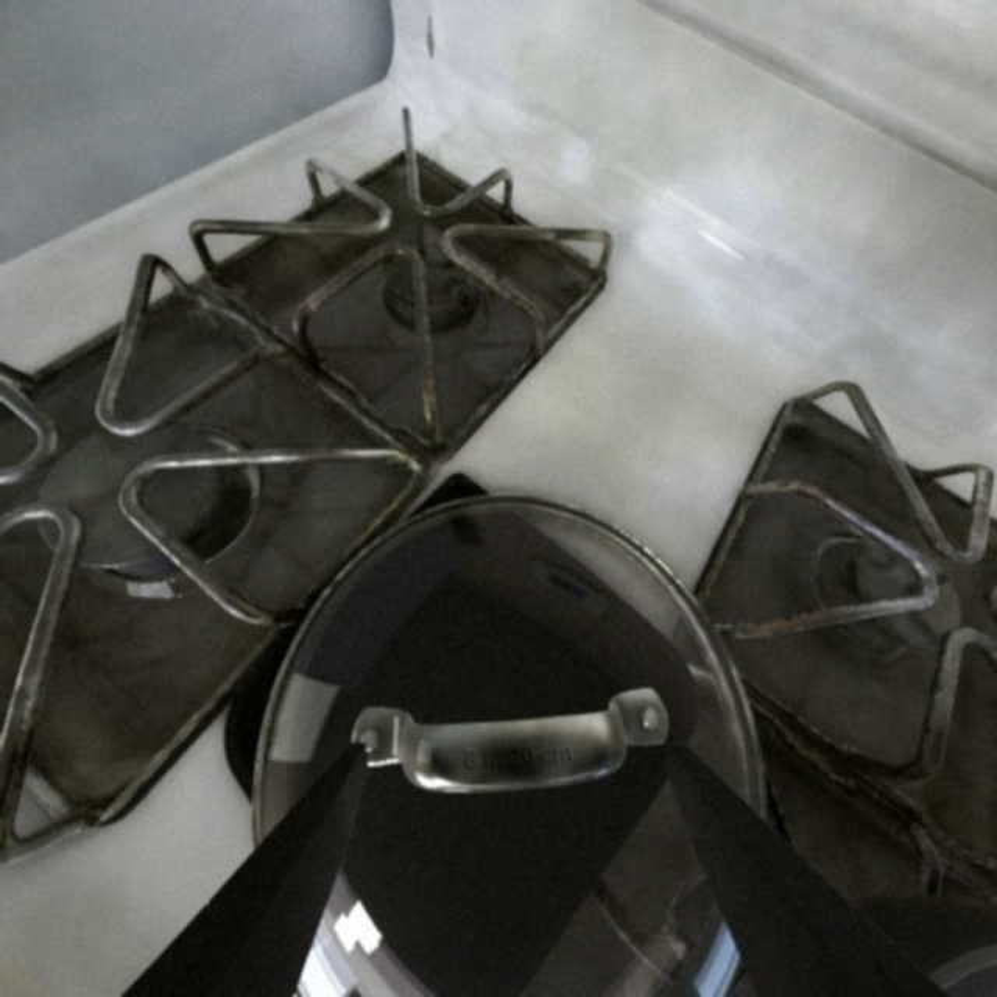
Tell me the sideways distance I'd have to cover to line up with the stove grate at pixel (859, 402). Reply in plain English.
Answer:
The horizontal offset in the image from the tool tip to the stove grate at pixel (859, 402) is 23.2 cm right.
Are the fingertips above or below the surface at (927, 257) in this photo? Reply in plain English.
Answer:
In the photo, the fingertips are below the surface at (927, 257).
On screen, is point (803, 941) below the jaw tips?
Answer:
Yes.
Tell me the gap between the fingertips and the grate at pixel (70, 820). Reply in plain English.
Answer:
The grate at pixel (70, 820) is located 18.3 cm from the end effector's fingertips.
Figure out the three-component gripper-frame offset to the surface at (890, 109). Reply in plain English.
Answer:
To bring the fingertips to the surface at (890, 109), the gripper must move 20.6 cm right, 25.5 cm up and 14.6 cm forward.
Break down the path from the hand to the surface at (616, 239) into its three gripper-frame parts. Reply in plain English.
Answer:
The displacement from the fingertips to the surface at (616, 239) in the end-effector frame is 10.0 cm right, 25.0 cm up and 25.8 cm forward.
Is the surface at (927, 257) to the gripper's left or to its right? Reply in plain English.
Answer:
Relative to my fingers, the surface at (927, 257) is on my right.
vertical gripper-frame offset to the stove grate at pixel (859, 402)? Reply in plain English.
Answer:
According to the wrist camera, the stove grate at pixel (859, 402) sits relative to the claw's center line at 10.4 cm up.
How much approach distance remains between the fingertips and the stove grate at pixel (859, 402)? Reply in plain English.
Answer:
The forward distance from the fingertips along the approach axis to the stove grate at pixel (859, 402) is 14.4 cm.
